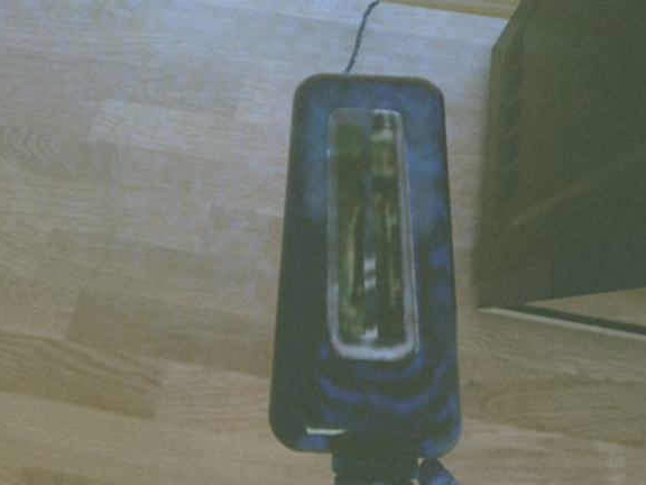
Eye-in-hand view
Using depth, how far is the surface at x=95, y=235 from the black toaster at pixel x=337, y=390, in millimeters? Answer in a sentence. In the real scene, the surface at x=95, y=235 and the black toaster at pixel x=337, y=390 are separated by 305 millimeters, point to point.
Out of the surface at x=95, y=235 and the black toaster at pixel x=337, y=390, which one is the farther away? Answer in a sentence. Depth comparison of the surface at x=95, y=235 and the black toaster at pixel x=337, y=390: the farther is the surface at x=95, y=235.
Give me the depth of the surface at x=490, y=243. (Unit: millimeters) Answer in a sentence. In camera coordinates, the surface at x=490, y=243 has a depth of 290 millimeters.
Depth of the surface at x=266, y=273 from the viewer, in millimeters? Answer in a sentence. The range from the camera to the surface at x=266, y=273 is 319 millimeters.
